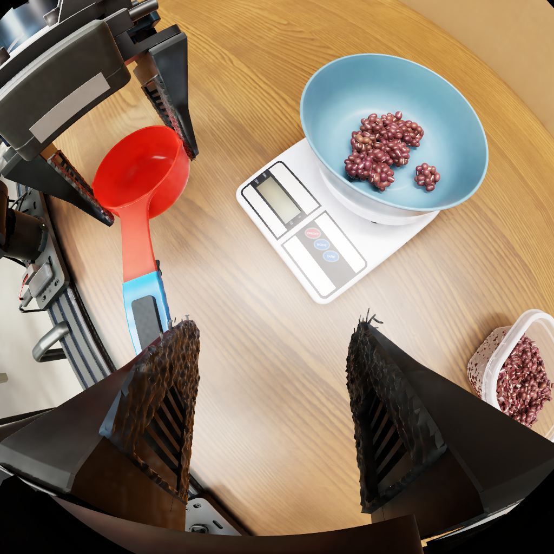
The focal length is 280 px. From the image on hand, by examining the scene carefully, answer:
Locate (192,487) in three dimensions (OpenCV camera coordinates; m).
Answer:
(-0.098, 0.245, 0.253)

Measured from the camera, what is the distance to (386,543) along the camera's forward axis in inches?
0.84

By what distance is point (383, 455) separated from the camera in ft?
0.219

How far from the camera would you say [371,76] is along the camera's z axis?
0.724 ft

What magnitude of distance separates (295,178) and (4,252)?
355mm

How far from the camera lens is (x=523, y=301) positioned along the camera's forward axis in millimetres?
256

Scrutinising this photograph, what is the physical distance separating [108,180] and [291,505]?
37.3 centimetres

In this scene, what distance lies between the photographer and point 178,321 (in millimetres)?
292

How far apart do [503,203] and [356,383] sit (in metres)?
0.352

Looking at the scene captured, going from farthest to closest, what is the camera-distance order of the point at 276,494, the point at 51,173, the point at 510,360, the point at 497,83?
the point at 497,83 → the point at 276,494 → the point at 510,360 → the point at 51,173

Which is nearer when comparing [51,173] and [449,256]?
[51,173]

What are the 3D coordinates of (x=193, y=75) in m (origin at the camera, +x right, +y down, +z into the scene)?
(-0.126, -0.303, 0.334)

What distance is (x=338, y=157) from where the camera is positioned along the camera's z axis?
0.253 meters

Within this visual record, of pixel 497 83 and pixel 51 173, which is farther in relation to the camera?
pixel 497 83

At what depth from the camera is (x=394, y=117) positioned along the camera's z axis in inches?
9.30

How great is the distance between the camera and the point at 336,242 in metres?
0.264

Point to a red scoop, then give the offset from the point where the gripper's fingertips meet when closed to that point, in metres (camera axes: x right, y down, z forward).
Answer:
(138, 191), offset (-0.096, -0.082, 0.074)

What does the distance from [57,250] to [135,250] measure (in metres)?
0.275
